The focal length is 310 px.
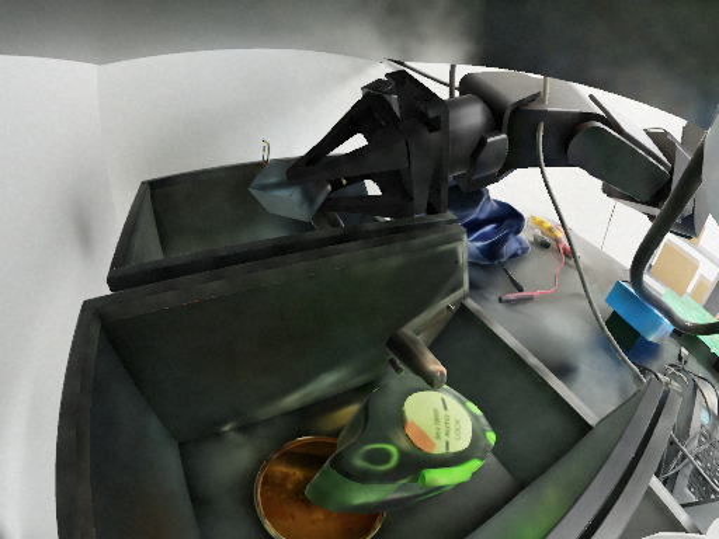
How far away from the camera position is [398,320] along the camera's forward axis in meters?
0.20

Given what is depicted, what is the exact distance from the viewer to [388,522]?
13.8 cm

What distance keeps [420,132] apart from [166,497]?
0.23 m

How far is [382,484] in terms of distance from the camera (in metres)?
0.11

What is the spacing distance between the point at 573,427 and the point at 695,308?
468 mm

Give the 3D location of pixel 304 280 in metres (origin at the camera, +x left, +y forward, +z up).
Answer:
(0.025, 0.142, -0.005)

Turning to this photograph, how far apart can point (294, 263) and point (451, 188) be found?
0.606 ft

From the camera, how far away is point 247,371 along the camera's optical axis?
0.512 feet

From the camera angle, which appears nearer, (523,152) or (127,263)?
(127,263)

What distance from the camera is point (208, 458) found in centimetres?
15.7

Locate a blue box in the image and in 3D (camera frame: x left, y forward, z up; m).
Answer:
(636, 319), at (-0.300, 0.244, -0.054)

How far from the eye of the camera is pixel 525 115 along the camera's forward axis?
181 millimetres

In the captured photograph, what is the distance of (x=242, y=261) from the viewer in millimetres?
143

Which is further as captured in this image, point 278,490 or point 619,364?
point 619,364

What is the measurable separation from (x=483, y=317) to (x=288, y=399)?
0.479 ft

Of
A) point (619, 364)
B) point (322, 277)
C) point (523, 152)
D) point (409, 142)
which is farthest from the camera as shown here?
point (619, 364)

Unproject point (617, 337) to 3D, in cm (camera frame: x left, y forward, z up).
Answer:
(-30.7, 28.1, -8.1)

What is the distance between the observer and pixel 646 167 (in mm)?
191
